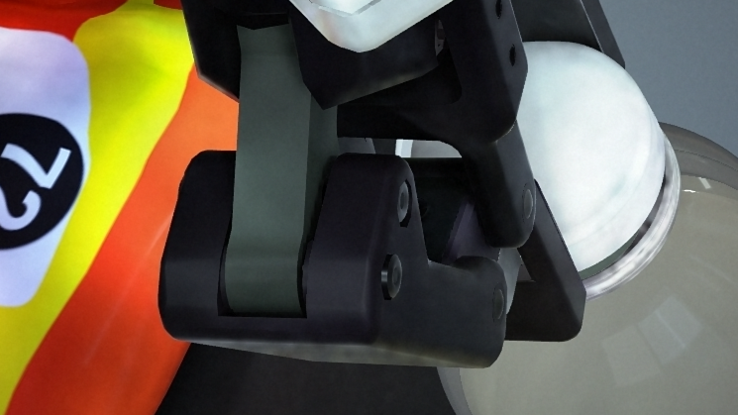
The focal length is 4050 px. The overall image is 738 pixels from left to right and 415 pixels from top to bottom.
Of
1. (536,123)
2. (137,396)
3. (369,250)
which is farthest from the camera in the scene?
(137,396)

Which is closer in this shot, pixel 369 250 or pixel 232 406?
pixel 369 250

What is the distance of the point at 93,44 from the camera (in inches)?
32.59

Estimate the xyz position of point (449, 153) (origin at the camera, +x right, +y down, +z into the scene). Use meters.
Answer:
(0.011, -0.008, 0.576)

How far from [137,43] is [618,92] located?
268mm

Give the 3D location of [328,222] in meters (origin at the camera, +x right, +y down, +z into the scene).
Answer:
(-0.005, 0.002, 0.478)

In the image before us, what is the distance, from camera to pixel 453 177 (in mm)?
535

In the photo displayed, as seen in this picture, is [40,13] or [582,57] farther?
[40,13]

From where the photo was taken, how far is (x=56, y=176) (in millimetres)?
806

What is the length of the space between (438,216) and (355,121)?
18 mm

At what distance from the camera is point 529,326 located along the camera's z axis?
1.879 feet

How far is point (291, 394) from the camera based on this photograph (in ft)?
2.691

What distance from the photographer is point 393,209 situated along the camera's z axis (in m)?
0.480

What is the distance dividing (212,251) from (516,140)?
6.5cm

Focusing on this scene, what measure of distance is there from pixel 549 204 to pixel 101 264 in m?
0.243

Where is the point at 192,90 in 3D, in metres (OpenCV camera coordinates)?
(-0.036, -0.024, 0.818)

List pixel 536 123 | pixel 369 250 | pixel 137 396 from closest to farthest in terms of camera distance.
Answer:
1. pixel 369 250
2. pixel 536 123
3. pixel 137 396

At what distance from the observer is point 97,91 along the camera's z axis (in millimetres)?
819

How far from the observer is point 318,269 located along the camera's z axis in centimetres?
47.6

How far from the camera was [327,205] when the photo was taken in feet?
1.573

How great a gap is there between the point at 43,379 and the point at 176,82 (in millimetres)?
71

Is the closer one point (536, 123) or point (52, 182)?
point (536, 123)

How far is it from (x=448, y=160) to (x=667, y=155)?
5.4cm
